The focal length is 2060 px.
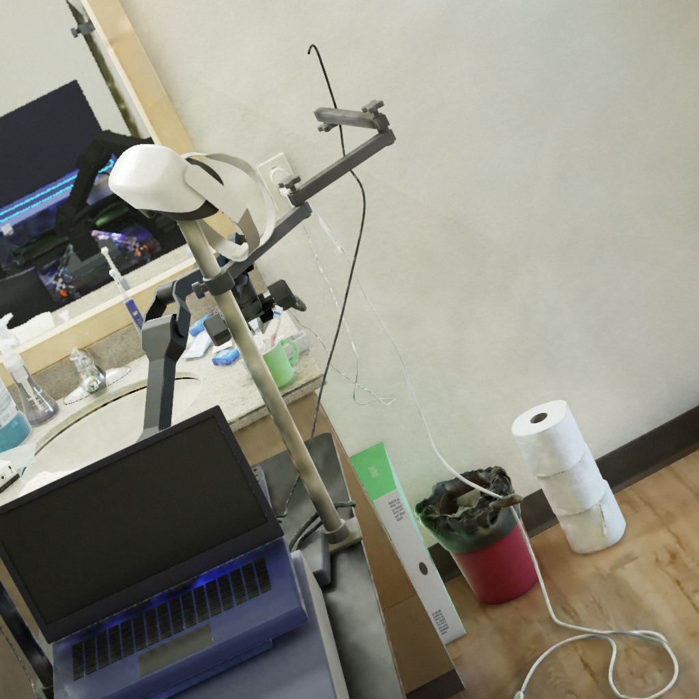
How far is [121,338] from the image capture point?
4.497 metres

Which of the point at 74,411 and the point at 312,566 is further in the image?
the point at 74,411

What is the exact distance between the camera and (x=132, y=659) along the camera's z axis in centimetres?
313.1

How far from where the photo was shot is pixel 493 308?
4.683 meters

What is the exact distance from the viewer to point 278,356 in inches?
157.98

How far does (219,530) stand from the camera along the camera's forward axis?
3.267 m

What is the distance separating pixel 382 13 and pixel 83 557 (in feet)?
5.356

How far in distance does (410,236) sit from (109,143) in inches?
27.72

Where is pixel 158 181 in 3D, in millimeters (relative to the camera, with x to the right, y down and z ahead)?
(-291, -255, 3133)

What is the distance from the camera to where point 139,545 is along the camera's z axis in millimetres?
3261

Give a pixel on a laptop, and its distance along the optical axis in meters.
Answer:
(156, 540), 3.262 meters

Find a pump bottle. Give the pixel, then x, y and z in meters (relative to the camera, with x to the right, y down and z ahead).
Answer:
(37, 410), at (-0.667, 0.131, 4.417)

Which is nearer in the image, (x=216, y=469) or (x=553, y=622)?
(x=216, y=469)

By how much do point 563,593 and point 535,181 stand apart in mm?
921

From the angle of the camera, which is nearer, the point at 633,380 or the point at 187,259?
the point at 187,259

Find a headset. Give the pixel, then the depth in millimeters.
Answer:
(147,165), 3172 millimeters

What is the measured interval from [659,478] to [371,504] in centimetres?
97.1

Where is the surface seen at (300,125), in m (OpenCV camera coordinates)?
(-0.107, -0.484, 4.450)

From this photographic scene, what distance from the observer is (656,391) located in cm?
483.8

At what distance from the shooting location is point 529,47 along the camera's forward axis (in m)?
4.503
